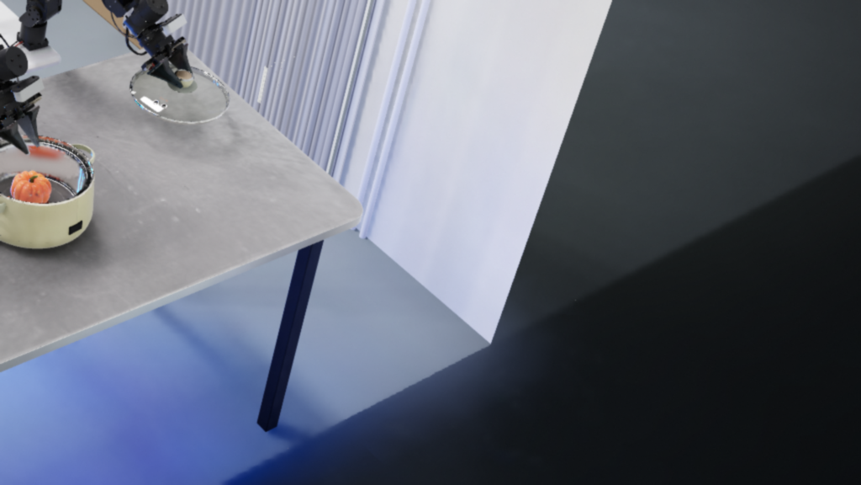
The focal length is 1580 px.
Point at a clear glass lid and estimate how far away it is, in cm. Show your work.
Position in the image: (171, 104)
Opposite edges: (129, 86), (229, 102)
Span in the image = sqrt((229 - 129)^2 + (102 - 86)^2) = 101 px
Real span: about 23.6 cm
Distance from the camera = focal length * real span / span in the image = 1580 * 23.6 / 101 = 369.2 cm
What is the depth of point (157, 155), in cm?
366.9
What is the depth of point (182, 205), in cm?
354.9
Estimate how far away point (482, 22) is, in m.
4.229
